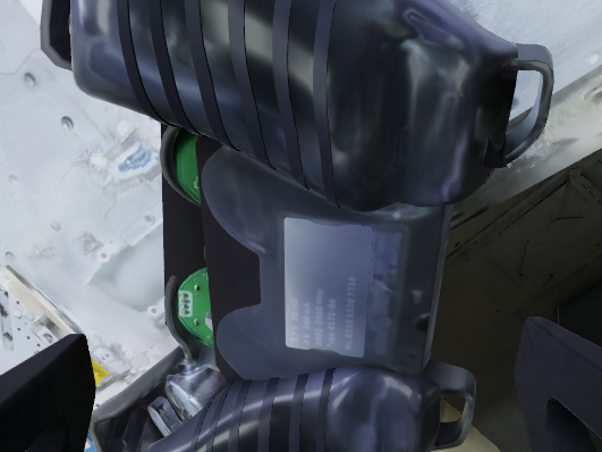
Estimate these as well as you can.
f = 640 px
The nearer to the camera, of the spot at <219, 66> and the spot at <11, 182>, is the spot at <219, 66>.
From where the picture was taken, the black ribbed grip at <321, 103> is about 11.2 centimeters away.
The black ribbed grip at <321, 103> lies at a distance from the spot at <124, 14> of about 3.6 centimeters.
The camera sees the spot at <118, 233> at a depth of 22.0 centimeters.
